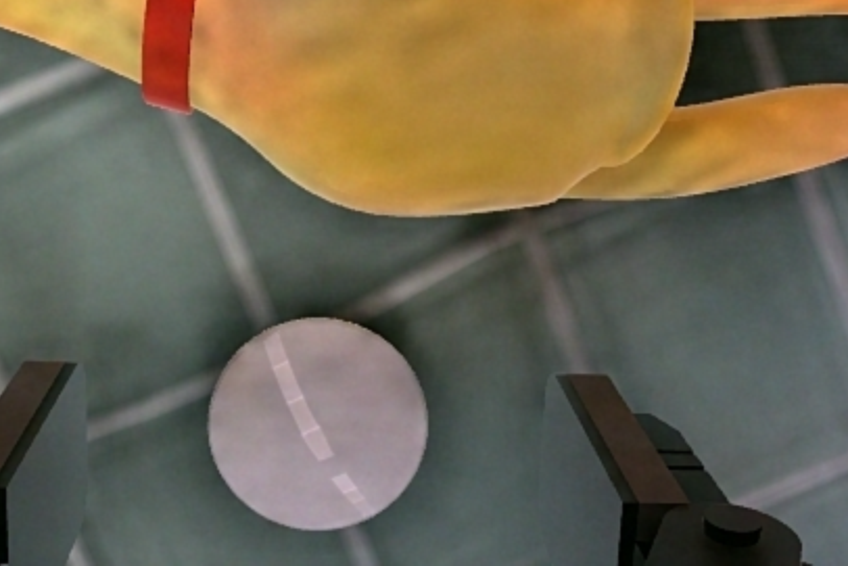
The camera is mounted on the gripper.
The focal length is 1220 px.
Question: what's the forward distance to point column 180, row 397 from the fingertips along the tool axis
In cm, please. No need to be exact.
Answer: Estimated 2cm.

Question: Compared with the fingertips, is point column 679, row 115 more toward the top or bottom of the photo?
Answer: Point column 679, row 115 is nearer the top of the photo than the fingertips.

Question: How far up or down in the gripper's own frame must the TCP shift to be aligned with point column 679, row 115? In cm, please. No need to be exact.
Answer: Move 4cm up.

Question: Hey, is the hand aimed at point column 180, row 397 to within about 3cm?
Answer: Yes

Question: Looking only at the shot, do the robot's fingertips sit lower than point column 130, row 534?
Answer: No.

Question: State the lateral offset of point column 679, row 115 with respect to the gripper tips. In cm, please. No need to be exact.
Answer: Approximately 5cm to the right.

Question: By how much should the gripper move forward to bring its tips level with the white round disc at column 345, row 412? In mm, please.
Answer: Close to 8mm.

